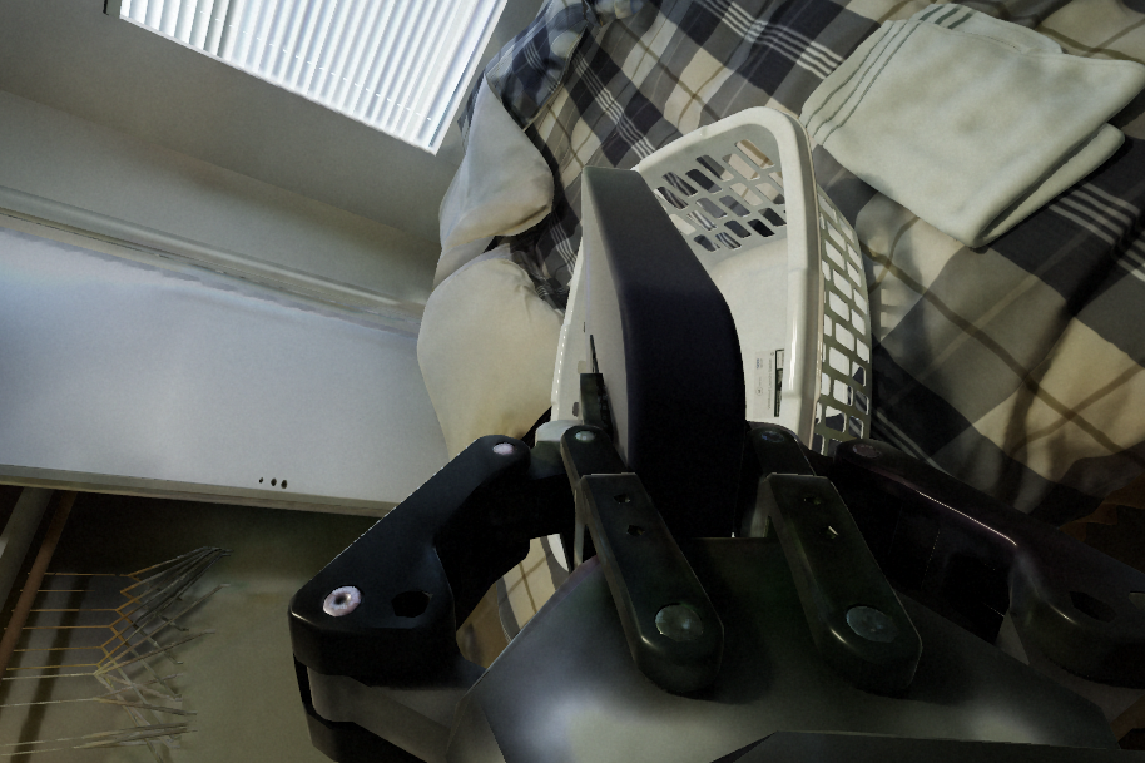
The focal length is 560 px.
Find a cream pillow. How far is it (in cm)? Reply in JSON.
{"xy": [516, 193], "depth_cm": 147.7}
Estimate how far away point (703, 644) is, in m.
0.070
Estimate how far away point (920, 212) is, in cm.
68.4
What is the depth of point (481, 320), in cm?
127.0
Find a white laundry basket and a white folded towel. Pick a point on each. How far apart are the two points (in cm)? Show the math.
White laundry basket: pixel (814, 316), depth ≈ 54.9 cm
White folded towel: pixel (925, 129), depth ≈ 72.2 cm
Difference across the image ≈ 33.1 cm
Depth difference = 72.2 - 54.9 = 17.3 cm
Straight-line distance = sqrt(difference across the image^2 + depth difference^2) = sqrt(33.1^2 + 17.3^2) = 37.3 cm
